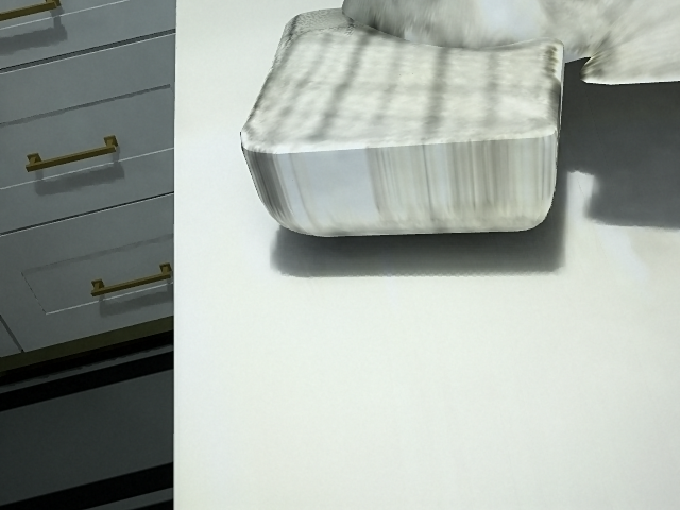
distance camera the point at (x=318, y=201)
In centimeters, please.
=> 18.7
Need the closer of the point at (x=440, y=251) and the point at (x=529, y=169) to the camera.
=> point at (x=529, y=169)
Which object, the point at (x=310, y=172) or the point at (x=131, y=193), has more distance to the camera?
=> point at (x=131, y=193)
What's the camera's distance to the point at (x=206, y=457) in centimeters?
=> 15.9
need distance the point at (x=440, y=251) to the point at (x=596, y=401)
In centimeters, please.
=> 6.3
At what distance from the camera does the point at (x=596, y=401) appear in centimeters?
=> 15.3
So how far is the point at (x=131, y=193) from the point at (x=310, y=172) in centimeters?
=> 112.4
